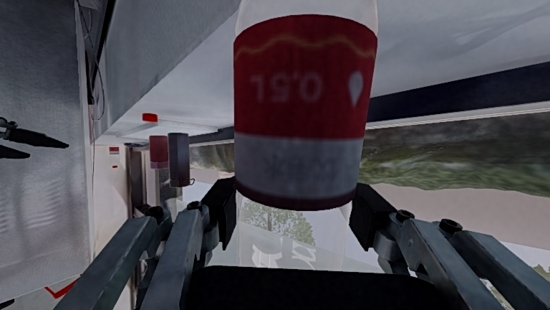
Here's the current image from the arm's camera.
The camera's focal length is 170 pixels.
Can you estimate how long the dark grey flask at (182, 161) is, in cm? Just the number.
17.0
